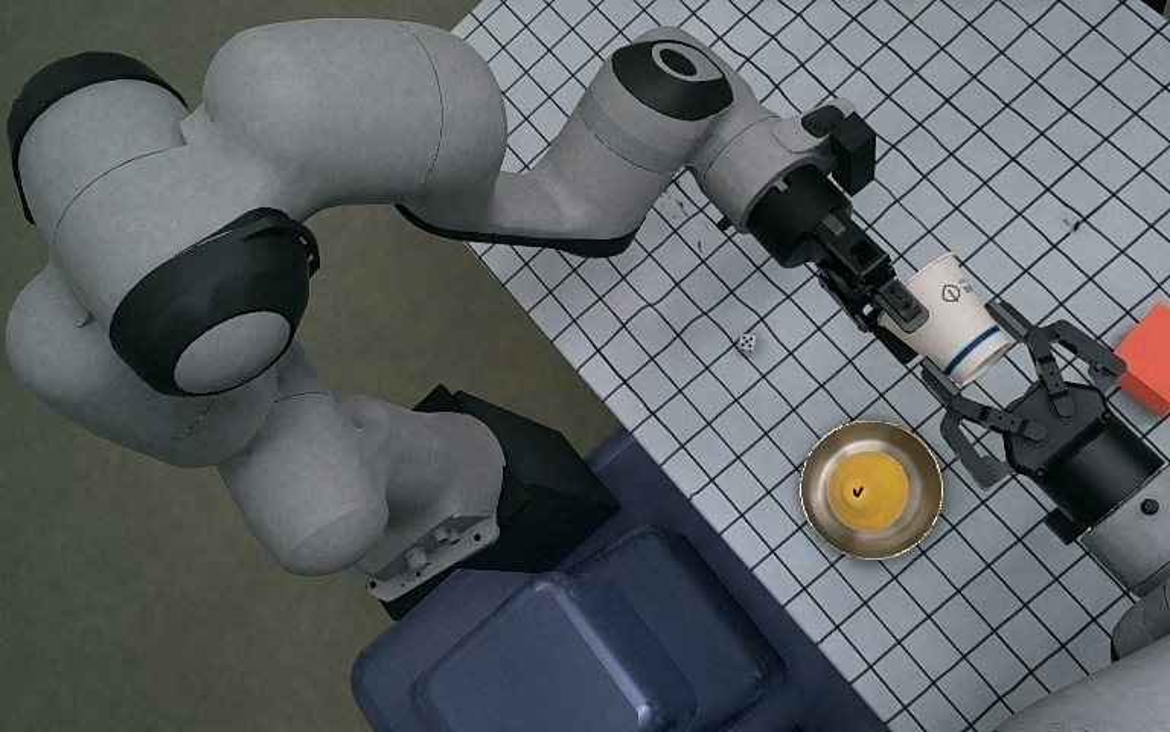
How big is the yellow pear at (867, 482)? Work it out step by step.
True size ≈ 7.6 cm
Endpoints: (867, 451), (867, 532)
Size in pixels = 532 - 451 = 81 px
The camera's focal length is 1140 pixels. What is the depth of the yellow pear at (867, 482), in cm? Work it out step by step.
Distance = focal length · true size / size in pixels = 1140 · 7.6 / 81 = 107.0 cm
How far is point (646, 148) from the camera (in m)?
0.85
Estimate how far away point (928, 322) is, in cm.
85.5
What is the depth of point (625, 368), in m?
1.22
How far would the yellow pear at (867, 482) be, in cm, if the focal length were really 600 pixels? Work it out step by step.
Distance = focal length · true size / size in pixels = 600 · 7.6 / 81 = 56.3 cm
